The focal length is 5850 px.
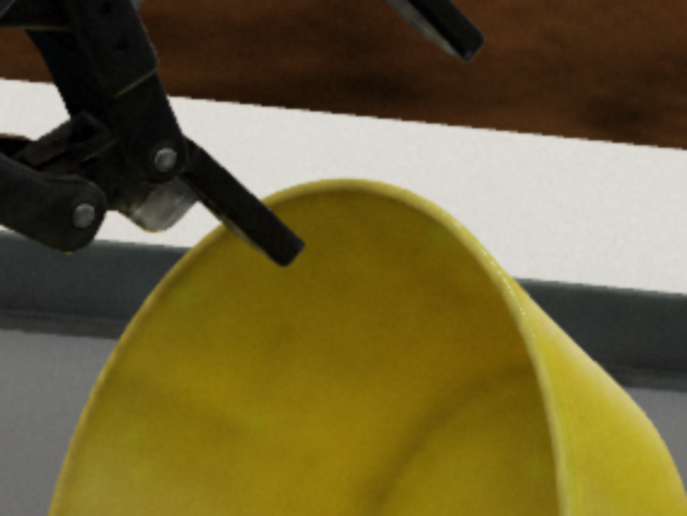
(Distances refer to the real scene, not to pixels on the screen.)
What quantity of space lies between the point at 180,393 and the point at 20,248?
9.33 inches

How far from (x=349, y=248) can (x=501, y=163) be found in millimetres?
363

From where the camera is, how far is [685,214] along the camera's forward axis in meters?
1.554

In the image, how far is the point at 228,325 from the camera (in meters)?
1.249

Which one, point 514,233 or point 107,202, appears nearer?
point 107,202

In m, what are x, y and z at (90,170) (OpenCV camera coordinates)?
(-0.048, -0.017, 1.115)

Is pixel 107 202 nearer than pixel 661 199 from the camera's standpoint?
Yes

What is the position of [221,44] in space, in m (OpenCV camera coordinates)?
(-0.066, -0.115, 3.148)

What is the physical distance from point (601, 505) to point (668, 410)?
0.307 metres

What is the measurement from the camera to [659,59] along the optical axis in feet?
10.154

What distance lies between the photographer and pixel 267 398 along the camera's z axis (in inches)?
49.58

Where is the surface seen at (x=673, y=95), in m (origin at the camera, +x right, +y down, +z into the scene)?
(0.175, -0.086, 3.102)

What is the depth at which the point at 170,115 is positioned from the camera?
1113 millimetres

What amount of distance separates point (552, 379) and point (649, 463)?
0.153 ft

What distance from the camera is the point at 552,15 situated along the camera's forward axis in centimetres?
309.8

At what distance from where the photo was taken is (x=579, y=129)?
312.3 centimetres

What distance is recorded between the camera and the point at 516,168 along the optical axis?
62.20 inches

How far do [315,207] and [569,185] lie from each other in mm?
363

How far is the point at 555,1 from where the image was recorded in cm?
309.4

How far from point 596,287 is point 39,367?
5.55 inches
